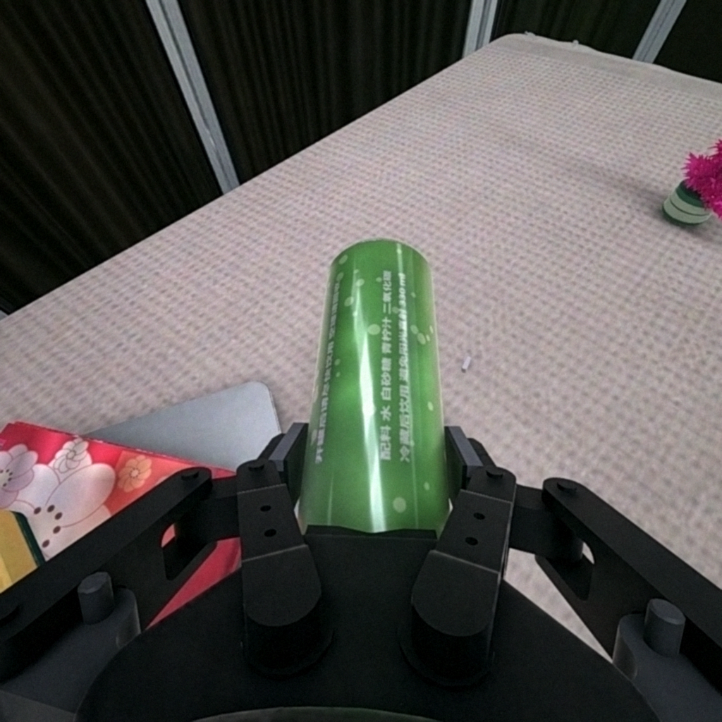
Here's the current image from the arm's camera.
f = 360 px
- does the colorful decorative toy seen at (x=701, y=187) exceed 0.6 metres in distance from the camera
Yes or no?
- no
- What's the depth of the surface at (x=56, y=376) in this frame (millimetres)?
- 274 millimetres
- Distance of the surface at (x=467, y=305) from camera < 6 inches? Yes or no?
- no
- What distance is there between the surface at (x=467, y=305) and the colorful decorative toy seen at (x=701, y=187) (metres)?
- 0.232 metres
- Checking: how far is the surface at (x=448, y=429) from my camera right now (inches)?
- 5.7 inches
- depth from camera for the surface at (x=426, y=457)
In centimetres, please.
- 12.1 centimetres
